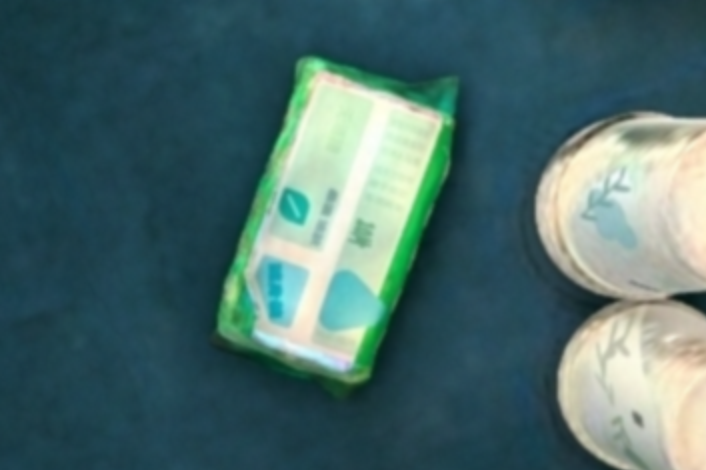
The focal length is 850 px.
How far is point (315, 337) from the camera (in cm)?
34.1
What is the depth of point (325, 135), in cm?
33.8
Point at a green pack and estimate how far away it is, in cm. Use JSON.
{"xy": [331, 211], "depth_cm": 34.1}
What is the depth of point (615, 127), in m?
0.341
